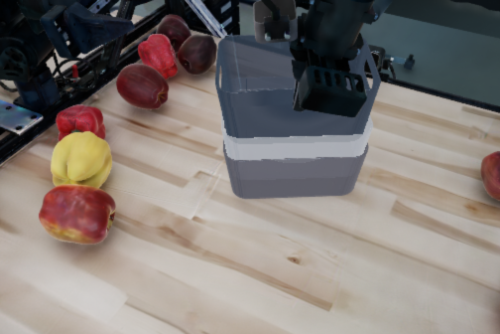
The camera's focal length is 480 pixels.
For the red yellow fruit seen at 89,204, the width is 8.9 centimetres.
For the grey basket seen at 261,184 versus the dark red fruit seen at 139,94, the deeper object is the dark red fruit.
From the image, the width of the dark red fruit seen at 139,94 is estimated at 8.4 centimetres.
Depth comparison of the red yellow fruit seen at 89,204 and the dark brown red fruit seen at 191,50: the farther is the dark brown red fruit.
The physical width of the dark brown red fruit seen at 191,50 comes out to 7.8 centimetres.
